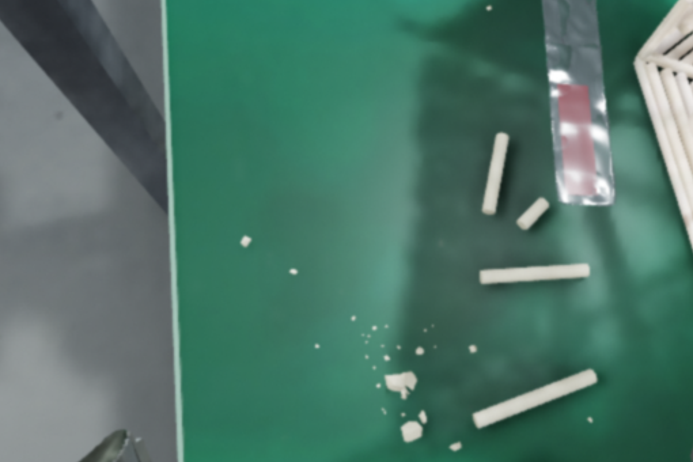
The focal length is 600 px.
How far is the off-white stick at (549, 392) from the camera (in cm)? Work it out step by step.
True size: about 4.2 cm
Edges: (474, 421), (595, 375)
Size in the image = sqrt((595 - 474)^2 + (421 - 375)^2) = 129 px
Distance from the camera = focal length * true size / size in the image = 600 * 4.2 / 129 = 19.5 cm
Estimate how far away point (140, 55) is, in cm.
102.4
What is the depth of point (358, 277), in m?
0.200
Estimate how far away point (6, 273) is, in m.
0.892
